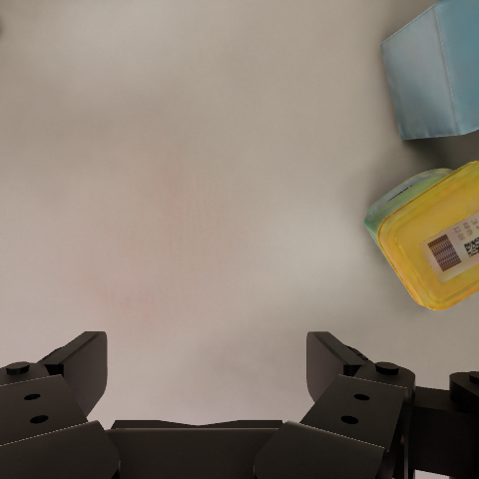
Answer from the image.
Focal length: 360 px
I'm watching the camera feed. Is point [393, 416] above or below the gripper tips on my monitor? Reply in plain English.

Point [393, 416] appears below the gripper tips in the shot.

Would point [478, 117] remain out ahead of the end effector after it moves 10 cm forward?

Nope

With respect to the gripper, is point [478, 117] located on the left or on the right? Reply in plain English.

To grasp point [478, 117], the jaws have to slide right.

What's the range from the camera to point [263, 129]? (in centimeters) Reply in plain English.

From the lens, point [263, 129] is about 26.8 cm away.

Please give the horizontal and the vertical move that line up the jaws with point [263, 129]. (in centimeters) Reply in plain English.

Relative to where the gripper currently aims, point [263, 129] lies 3.9 cm right and 12.4 cm up.

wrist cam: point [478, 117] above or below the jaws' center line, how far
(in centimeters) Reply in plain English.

The up/down move of the end effector in its own frame that lines it up with point [478, 117] is 11.0 cm up.

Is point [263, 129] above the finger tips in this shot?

Yep.

